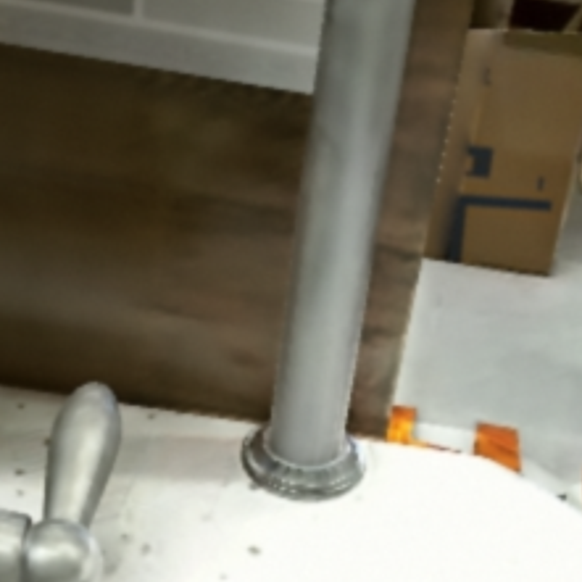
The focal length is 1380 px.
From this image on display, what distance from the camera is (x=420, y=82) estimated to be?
0.449 m

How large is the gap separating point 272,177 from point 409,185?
0.151 feet

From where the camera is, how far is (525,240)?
1766 mm

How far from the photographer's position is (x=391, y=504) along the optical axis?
0.496 meters

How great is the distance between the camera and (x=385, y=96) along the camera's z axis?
1.388 feet

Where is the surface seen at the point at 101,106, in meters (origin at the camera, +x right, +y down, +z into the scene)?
(-0.061, -0.060, 0.466)

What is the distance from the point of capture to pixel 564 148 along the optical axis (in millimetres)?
1690

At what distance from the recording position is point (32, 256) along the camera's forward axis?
49.9 centimetres

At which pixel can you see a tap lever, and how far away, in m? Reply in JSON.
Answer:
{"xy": [64, 575], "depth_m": 0.384}

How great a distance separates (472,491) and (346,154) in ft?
0.487

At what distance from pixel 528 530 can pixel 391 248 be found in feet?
0.373

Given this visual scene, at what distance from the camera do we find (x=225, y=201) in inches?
18.86

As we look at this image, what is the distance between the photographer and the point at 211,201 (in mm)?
480

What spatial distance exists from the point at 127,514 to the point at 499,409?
109.3 centimetres

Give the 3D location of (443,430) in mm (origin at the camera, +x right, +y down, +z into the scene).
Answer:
(165, 151, 1484)
